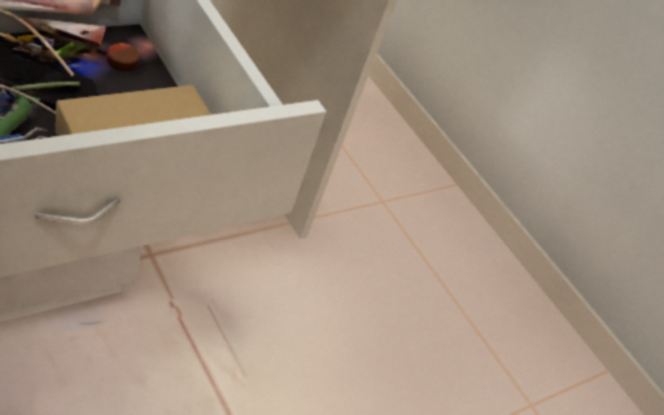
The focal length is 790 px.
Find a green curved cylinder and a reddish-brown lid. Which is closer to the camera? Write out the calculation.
Green curved cylinder: pixel (16, 119), depth ≈ 80.5 cm
Reddish-brown lid: pixel (126, 62), depth ≈ 91.8 cm
Compare the depths: 80.5 < 91.8
Answer: green curved cylinder
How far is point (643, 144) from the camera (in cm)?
146.0
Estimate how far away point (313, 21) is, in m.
1.441
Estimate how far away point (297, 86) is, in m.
1.530
